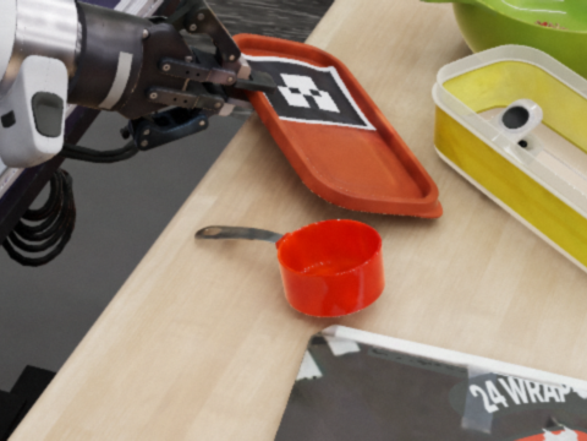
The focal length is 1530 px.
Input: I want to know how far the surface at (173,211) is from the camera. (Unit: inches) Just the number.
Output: 106.8
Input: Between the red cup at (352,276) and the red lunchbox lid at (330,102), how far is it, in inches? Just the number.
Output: 9.9
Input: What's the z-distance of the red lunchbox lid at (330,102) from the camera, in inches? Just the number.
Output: 49.0
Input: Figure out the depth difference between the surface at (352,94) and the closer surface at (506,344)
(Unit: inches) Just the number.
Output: 8.4
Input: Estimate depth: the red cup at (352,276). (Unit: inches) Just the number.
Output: 40.6
